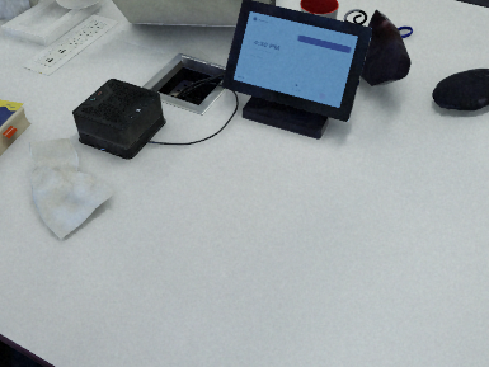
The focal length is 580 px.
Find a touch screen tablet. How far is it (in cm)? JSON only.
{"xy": [277, 65], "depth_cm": 109.9}
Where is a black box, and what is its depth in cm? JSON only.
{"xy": [121, 116], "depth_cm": 103.5}
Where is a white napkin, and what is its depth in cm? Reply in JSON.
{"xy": [61, 208], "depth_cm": 94.5}
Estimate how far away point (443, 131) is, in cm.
112.4
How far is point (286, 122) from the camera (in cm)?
110.5
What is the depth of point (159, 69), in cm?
126.2
